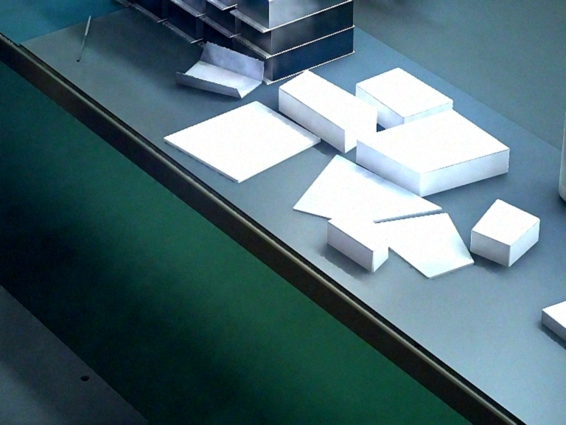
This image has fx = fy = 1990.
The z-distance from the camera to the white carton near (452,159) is 6 feet.
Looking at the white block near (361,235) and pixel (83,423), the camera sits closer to the white block near (361,235).
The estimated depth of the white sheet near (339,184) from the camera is 6 feet.
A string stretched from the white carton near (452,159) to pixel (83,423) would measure 2 feet.
